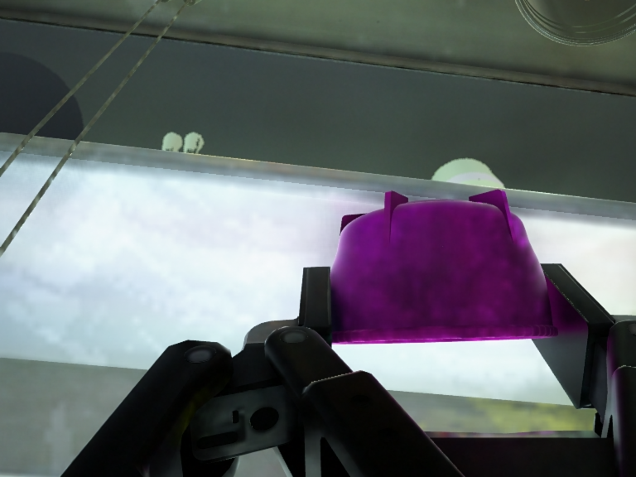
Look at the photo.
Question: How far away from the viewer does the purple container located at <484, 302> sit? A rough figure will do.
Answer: 13 centimetres or so.

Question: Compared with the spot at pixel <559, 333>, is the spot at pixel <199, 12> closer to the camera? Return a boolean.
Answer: false

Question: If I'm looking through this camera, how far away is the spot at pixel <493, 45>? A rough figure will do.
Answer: Close to 45 centimetres.

